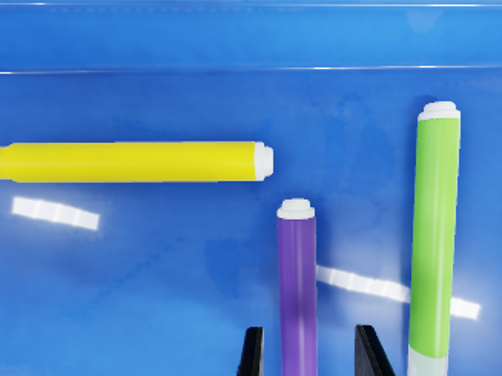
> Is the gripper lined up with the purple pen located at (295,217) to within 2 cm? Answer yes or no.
No.
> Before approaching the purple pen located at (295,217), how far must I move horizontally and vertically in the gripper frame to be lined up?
0.5 cm left, then 4.9 cm up.
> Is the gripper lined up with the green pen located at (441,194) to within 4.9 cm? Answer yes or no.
No.
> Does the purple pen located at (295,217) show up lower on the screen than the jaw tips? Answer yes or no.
No.
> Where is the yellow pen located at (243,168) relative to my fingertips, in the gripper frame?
2.4 cm left, then 6.8 cm up, then 0.7 cm forward.
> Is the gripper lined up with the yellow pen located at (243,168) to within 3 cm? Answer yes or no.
No.
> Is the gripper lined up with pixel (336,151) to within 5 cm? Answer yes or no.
No.
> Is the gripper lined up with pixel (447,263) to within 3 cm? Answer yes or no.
No.
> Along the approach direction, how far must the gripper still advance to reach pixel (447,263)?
~0.6 cm.
